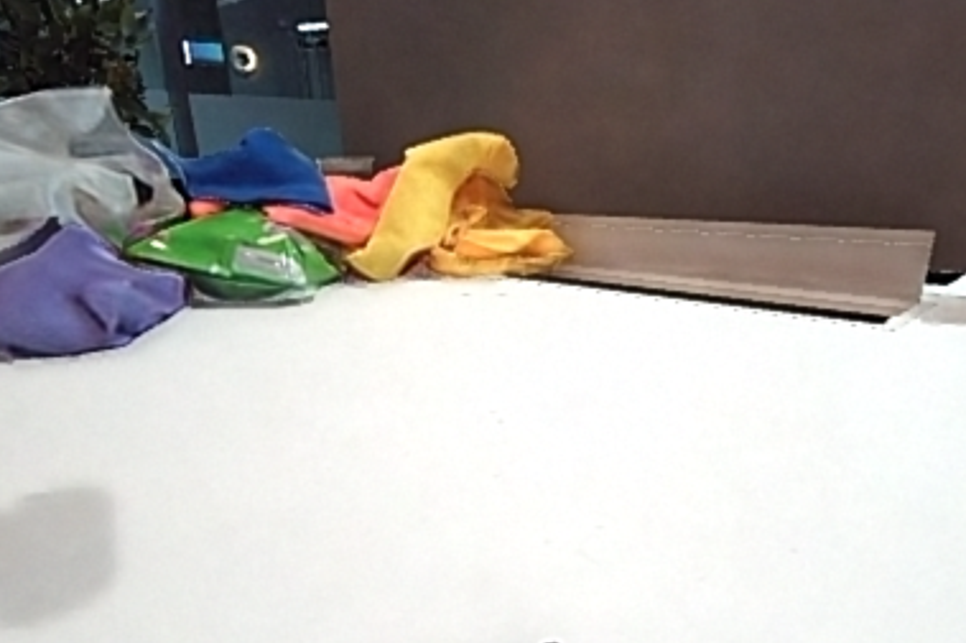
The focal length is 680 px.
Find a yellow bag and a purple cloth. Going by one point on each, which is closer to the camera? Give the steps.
Yellow bag: at (439, 215), depth ~ 67.0 cm
Purple cloth: at (93, 297), depth ~ 40.7 cm
Depths: 40.7 < 67.0
Answer: purple cloth
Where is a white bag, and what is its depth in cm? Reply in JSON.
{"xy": [70, 151], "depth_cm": 50.0}
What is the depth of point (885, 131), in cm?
52.7
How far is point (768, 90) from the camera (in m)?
0.57
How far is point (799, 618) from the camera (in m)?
0.16
